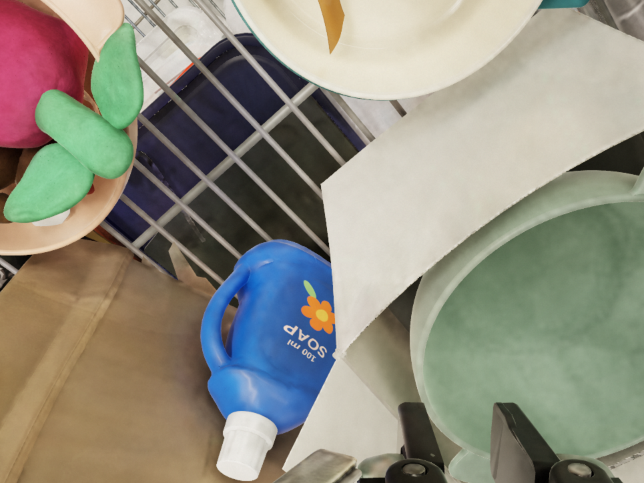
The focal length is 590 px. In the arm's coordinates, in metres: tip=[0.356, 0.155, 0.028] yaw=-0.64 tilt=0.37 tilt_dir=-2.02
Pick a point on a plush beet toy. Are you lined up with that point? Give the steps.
Plush beet toy: pixel (39, 65)
Spot straight below the gripper: (419, 310)
Gap right in the picture ~ -0.141 m
Gap up in the picture ~ 0.076 m
Picture right, in the arm's axes = (cos(yaw), sin(yaw)) = (cos(-0.64), sin(-0.64)) = (0.802, -0.597)
Picture up, in the arm's axes = (-sin(yaw), cos(yaw)) = (0.597, 0.802)
Move = gap right * picture right + gap up * picture up = -0.141 * (0.802, -0.597) + 0.076 * (0.597, 0.802) = (-0.068, 0.145) m
Goal = tip + move = (0.356, 0.155) + (-0.068, 0.145) = (0.288, 0.300) m
Length of the move = sqrt((-0.068)**2 + 0.145**2) = 0.160 m
Lined up (within 0.02 m)? 0.160 >= 0.02, so no
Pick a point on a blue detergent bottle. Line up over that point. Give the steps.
Blue detergent bottle: pixel (279, 323)
Spot straight below the gripper: (419, 310)
Gap right in the picture ~ -0.056 m
Gap up in the picture ~ -0.039 m
Picture right, in the arm's axes = (cos(yaw), sin(yaw)) = (cos(-0.64), sin(-0.64)) = (0.802, -0.597)
Picture up, in the arm's axes = (-sin(yaw), cos(yaw)) = (0.597, 0.802)
Move = gap right * picture right + gap up * picture up = -0.056 * (0.802, -0.597) + (-0.039) * (0.597, 0.802) = (-0.068, 0.002) m
Goal = tip + move = (0.356, 0.155) + (-0.068, 0.002) = (0.288, 0.157) m
Length of the move = sqrt((-0.068)**2 + 0.002**2) = 0.068 m
Lined up already (within 0.02 m)? 0.068 >= 0.02, so no
